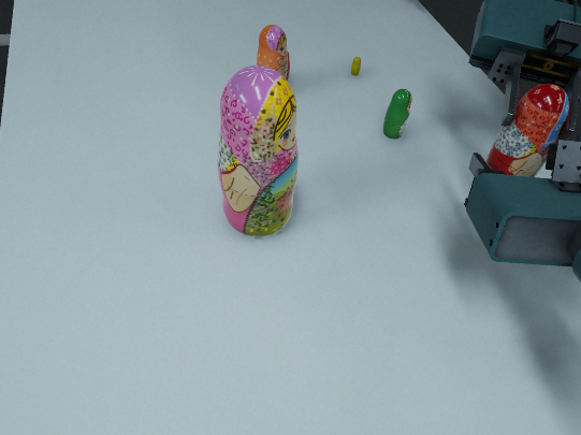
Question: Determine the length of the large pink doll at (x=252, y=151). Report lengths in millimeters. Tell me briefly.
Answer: 114 mm.

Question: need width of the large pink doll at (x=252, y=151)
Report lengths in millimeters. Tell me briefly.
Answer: 67 mm or so.

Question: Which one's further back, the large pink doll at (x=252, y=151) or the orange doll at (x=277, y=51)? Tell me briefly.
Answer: The orange doll, it's more distant.

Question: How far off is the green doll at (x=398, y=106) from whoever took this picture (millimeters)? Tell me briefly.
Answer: It's 592 mm away.

